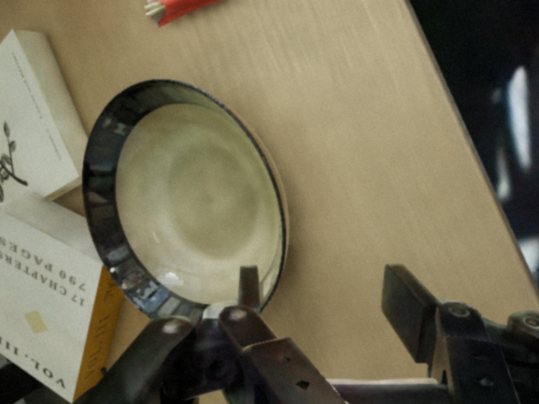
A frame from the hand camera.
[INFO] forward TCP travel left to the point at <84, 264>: 223 mm
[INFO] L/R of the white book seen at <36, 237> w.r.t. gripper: left
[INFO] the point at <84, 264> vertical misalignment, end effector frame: 85 mm down
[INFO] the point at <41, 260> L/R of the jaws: left
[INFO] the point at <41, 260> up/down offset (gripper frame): 89 mm down
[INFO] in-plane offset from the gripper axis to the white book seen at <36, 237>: 244 mm to the left and 61 mm down
